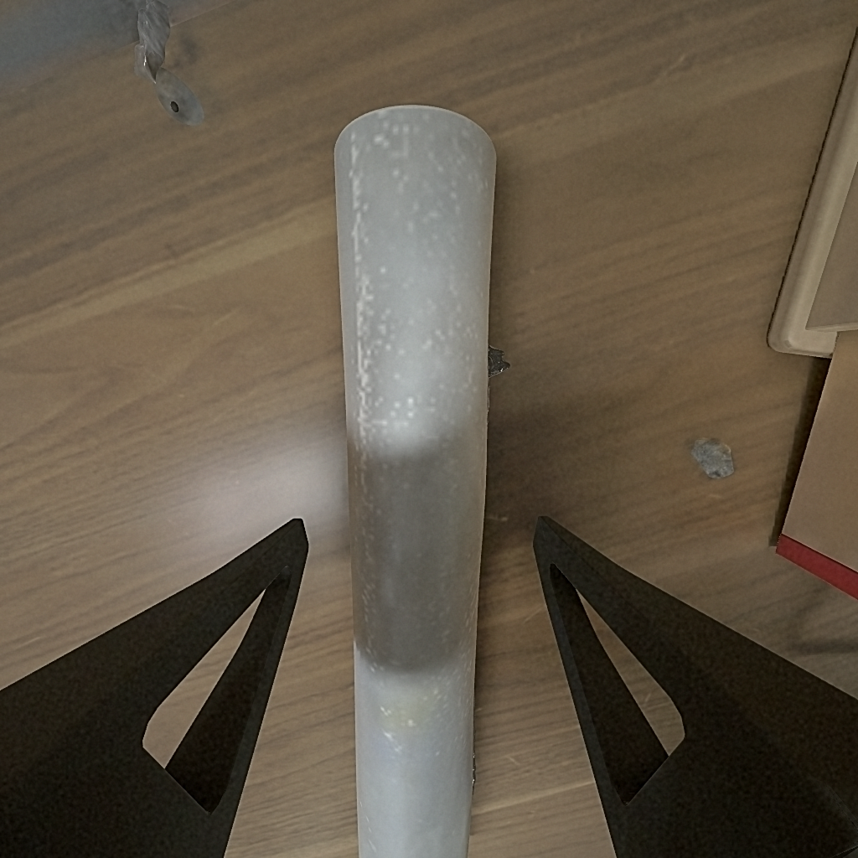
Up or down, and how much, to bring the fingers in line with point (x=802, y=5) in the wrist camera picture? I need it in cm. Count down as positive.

-15.6

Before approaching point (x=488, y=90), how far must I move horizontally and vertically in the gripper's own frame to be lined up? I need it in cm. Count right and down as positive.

(+2.4, -13.2)

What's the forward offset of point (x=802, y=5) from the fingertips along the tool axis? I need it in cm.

7.5

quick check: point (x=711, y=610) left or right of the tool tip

right

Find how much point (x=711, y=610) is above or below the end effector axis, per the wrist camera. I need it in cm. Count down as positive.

+6.0

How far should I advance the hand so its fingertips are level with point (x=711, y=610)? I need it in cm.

0.9

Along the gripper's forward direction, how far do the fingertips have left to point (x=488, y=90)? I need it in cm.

6.7

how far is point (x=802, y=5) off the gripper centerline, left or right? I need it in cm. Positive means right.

+12.6

